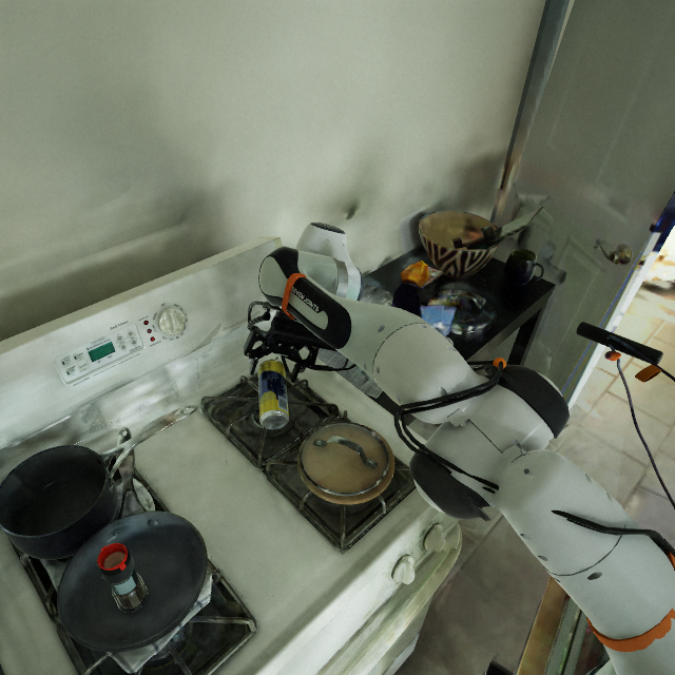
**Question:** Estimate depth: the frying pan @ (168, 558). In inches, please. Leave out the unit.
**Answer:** 32.0

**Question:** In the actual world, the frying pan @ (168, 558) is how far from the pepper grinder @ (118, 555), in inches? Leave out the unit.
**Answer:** 4.7

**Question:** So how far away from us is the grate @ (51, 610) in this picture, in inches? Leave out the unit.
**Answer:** 30.6

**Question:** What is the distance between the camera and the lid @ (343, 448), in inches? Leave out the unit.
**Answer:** 37.9

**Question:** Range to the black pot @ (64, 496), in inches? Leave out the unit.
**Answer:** 35.0

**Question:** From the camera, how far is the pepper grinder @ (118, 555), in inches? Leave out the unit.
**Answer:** 27.9

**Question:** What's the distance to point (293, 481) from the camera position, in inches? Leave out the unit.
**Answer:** 39.6

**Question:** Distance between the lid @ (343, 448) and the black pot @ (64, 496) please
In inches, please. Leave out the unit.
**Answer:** 19.2

